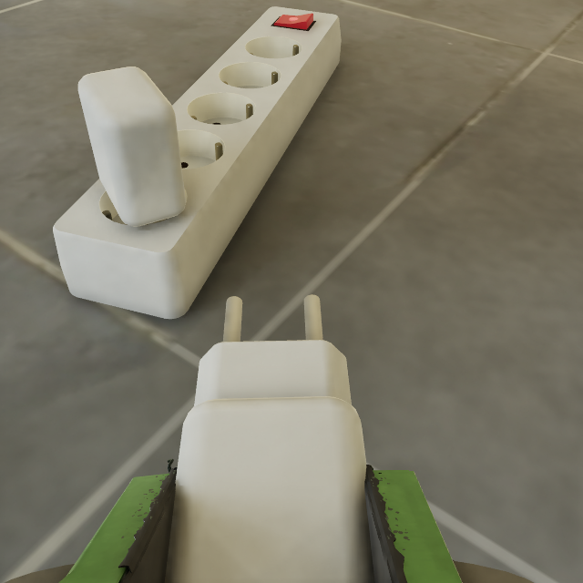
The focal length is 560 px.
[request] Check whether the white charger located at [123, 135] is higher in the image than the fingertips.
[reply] Yes.
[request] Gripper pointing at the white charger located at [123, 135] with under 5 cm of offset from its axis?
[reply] No.
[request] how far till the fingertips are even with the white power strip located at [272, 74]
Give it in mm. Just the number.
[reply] 250
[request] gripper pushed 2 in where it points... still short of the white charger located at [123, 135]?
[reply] Yes.
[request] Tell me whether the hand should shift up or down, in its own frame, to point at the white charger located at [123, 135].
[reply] up
